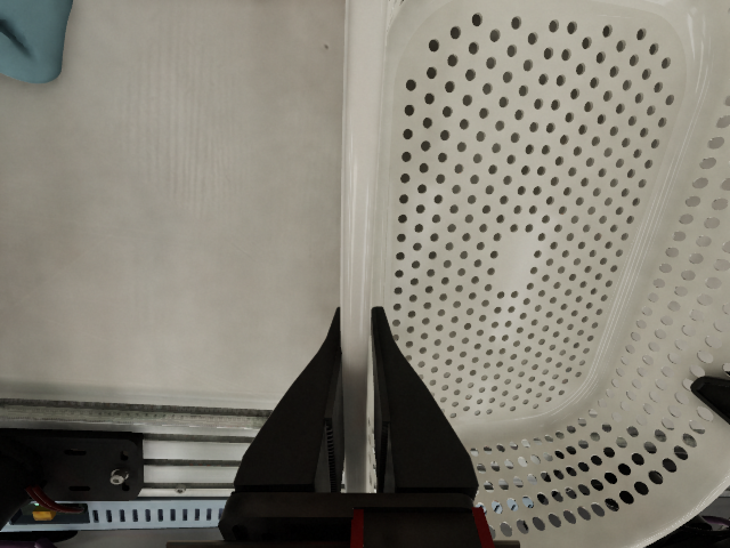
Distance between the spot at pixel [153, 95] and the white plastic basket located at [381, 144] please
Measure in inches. 5.1 in
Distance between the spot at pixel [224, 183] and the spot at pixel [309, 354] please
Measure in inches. 5.5 in
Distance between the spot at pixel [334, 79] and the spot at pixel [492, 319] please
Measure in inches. 7.4 in
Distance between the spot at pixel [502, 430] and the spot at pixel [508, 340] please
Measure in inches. 3.6 in
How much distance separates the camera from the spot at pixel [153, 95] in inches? 6.7 in
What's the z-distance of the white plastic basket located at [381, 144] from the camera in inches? 6.5 in
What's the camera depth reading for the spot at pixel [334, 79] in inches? 7.0 in
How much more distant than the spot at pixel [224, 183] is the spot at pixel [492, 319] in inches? 1.2 in
